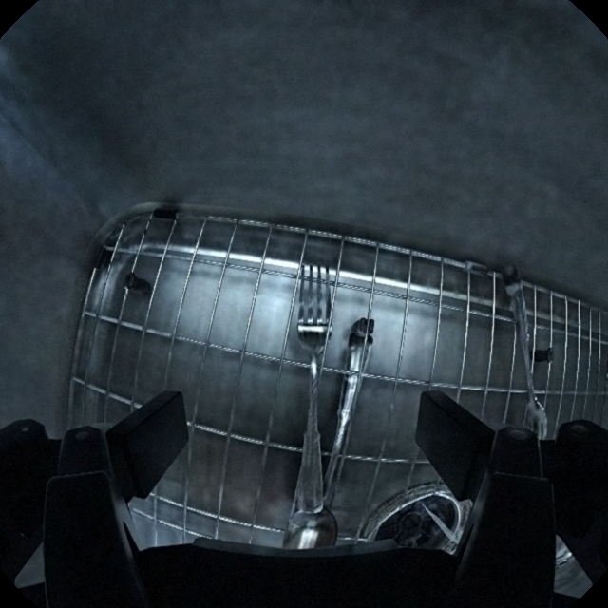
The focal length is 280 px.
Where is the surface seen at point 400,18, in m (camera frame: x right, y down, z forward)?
(0.033, -0.099, 0.055)

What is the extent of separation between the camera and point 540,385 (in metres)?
0.203

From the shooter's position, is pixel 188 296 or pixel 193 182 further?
pixel 188 296

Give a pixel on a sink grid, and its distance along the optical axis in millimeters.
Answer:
(363,325), 186 millimeters

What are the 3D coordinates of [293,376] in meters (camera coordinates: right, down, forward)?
(-0.008, 0.056, 0.207)

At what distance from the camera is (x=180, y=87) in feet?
0.315

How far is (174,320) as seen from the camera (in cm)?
21.3

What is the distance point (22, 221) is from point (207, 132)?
15.6 cm

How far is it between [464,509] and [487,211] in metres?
0.265

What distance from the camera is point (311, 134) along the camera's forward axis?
122 millimetres

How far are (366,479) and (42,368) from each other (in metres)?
0.289

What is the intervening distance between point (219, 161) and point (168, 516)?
29.1cm

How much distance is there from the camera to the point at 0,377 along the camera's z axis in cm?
11.1

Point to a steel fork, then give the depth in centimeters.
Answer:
(313, 490), 16.0 centimeters

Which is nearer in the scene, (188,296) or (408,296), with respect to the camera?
(408,296)

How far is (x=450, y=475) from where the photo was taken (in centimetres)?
6.1

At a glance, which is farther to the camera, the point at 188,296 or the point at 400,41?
the point at 188,296

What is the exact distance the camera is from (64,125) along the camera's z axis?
0.341 ft

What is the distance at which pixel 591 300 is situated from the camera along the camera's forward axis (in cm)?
19.8
